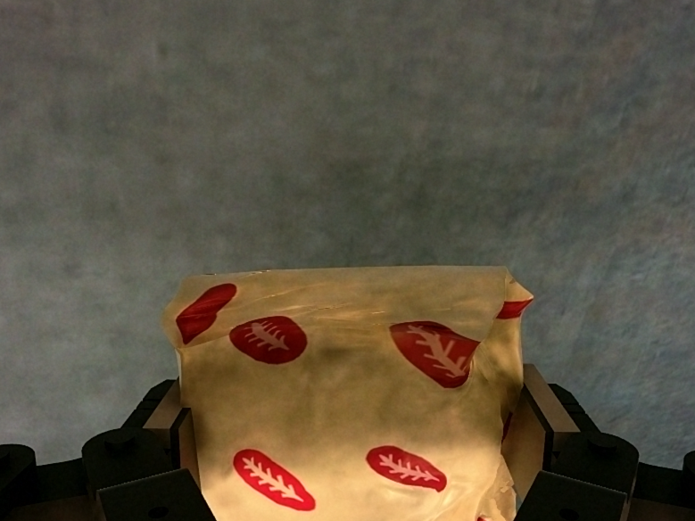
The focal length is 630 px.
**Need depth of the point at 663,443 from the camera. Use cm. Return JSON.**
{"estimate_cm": 30.6}

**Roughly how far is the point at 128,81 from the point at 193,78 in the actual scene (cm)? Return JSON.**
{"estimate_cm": 1.9}

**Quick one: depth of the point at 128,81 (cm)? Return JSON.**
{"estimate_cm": 19.0}

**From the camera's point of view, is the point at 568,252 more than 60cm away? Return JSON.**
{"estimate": false}

